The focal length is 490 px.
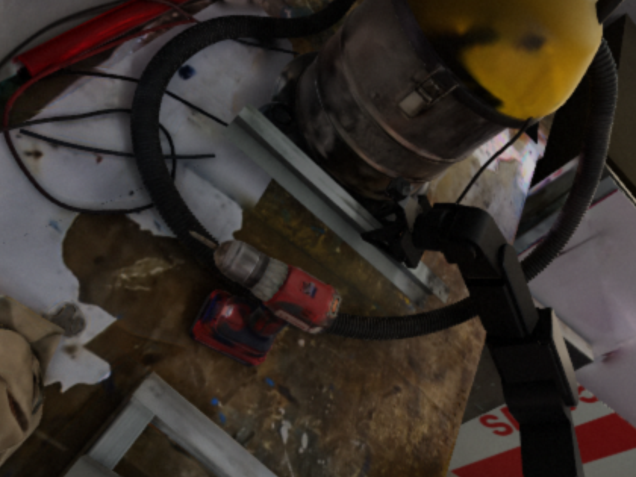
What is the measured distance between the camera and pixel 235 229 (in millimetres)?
822

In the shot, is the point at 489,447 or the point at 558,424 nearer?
the point at 558,424

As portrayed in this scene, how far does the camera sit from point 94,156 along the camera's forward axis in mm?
751

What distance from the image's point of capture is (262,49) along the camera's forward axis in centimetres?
100.2

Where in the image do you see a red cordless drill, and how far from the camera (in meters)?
(224, 327), 0.688 meters

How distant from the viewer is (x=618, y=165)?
1404 millimetres

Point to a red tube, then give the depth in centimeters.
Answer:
[79,43], 76.7 centimeters

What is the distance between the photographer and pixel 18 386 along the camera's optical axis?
543mm

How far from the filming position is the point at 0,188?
0.676 meters

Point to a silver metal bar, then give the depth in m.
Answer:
(188, 436), 0.627 m

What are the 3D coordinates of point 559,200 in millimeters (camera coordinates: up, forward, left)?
(106, 1309, -677)

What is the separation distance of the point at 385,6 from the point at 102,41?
17.69 inches

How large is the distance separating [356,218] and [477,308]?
235 mm

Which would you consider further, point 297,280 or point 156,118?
point 156,118

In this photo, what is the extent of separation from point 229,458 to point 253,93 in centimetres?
63.5

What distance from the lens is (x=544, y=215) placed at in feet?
4.430

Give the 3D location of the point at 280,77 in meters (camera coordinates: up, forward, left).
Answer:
(0.289, 0.892, 0.065)

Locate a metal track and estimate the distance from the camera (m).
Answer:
[268, 156], 0.791 m

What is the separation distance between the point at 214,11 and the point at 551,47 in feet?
2.183

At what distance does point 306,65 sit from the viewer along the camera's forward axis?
0.910 m

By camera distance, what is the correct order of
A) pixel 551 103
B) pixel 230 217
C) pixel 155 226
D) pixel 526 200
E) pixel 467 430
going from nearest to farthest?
pixel 551 103, pixel 155 226, pixel 230 217, pixel 526 200, pixel 467 430
